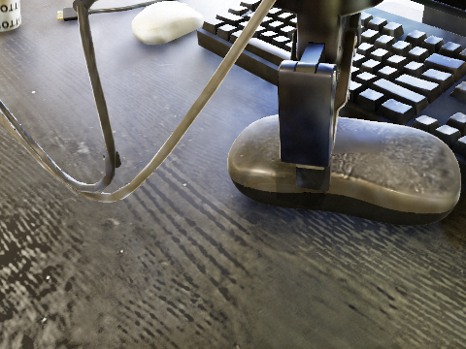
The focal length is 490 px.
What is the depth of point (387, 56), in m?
0.471
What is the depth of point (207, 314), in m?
0.310
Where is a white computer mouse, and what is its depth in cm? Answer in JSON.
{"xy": [169, 23], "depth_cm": 59.3}
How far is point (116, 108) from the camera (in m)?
0.501
